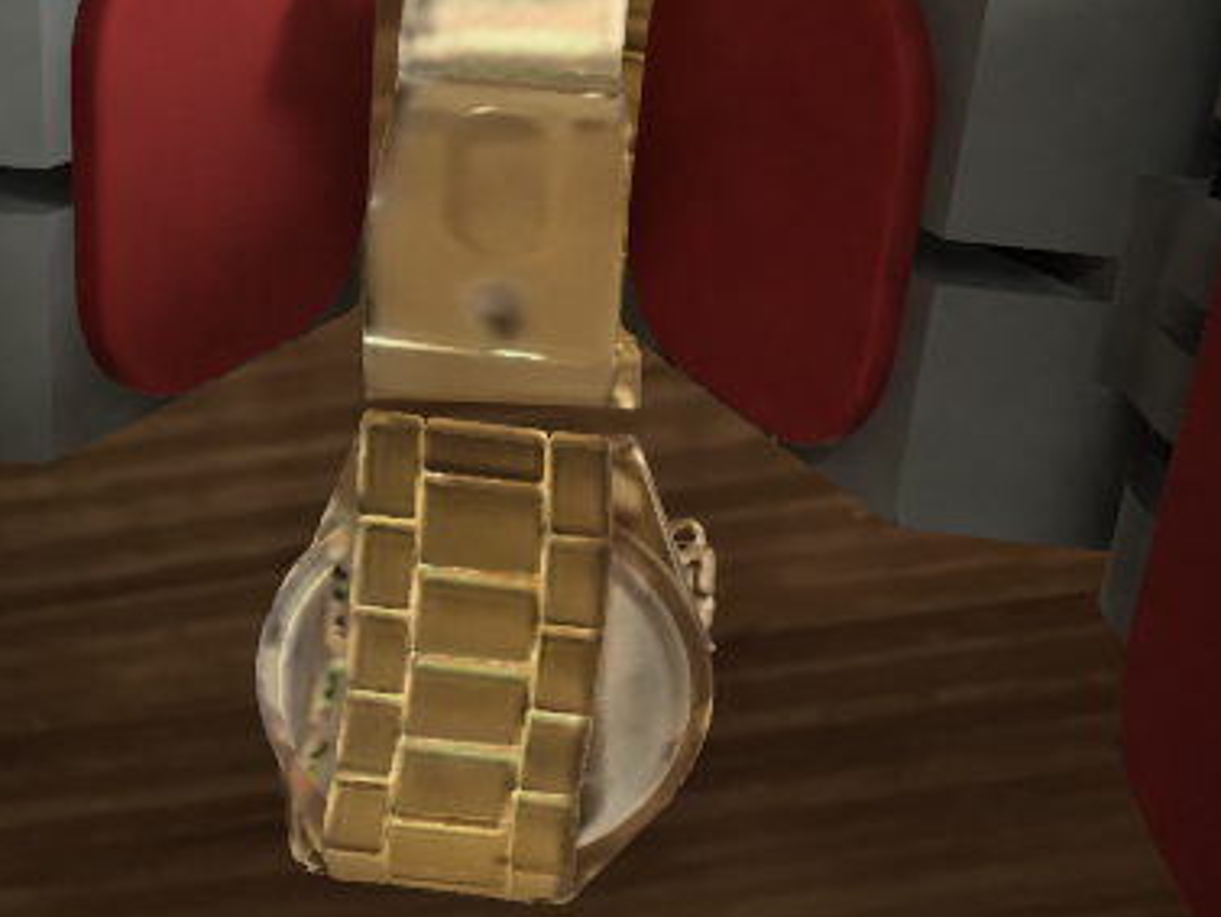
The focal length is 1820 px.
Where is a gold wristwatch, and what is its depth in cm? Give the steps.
Position in the image: (412, 695)
Edge pixels: (262, 637), (712, 682)
Apparent size = √((712 − 262)² + (682 − 637)²) = 452 px
Actual size ≈ 4.1 cm
Distance from the camera = focal length × actual size / apparent size = 1820 × 4.1 / 452 = 16.5 cm
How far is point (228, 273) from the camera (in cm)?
11.9
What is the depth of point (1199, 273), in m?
0.096
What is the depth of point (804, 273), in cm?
11.3
